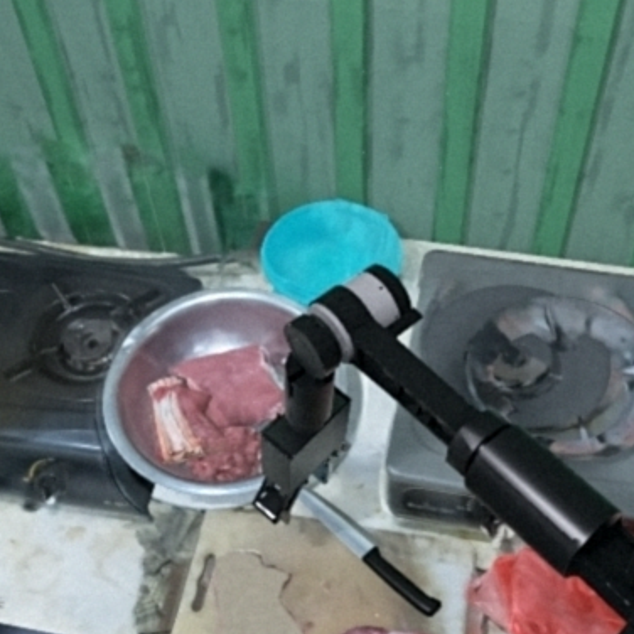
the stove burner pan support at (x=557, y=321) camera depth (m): 1.30
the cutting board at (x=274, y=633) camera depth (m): 1.18
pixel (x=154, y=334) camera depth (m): 1.39
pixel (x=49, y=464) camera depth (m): 1.38
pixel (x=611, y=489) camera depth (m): 1.16
